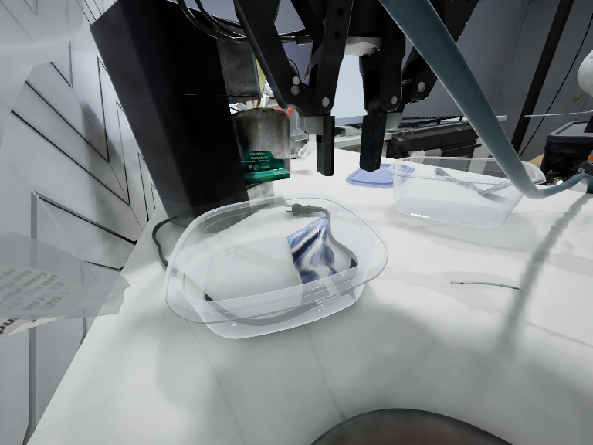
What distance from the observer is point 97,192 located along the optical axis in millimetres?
235

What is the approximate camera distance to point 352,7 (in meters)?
0.108

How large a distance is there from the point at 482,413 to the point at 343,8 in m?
0.214

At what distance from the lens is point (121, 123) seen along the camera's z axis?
1.185 ft

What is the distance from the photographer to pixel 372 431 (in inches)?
3.23

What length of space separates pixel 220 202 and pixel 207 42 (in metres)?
0.186

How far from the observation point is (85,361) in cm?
14.6

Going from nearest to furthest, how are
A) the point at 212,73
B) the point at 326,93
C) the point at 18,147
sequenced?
the point at 326,93
the point at 18,147
the point at 212,73

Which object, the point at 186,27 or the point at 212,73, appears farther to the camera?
the point at 212,73

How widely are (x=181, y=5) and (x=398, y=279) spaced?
0.305m

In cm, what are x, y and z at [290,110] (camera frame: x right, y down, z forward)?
(-1.5, -28.2, 52.0)

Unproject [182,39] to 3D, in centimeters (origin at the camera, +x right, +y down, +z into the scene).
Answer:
(-11.9, -19.1, 21.5)

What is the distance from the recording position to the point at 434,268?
0.199m

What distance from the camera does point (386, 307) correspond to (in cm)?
16.5

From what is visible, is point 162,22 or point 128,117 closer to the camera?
point 162,22

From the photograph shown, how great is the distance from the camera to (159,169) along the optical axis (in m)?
0.288

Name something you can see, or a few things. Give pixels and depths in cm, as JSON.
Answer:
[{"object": "crumpled snack wrapper", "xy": [306, 259], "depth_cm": 20.2}, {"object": "clear plastic container", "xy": [459, 187], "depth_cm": 23.3}]

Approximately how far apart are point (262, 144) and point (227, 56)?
0.228m
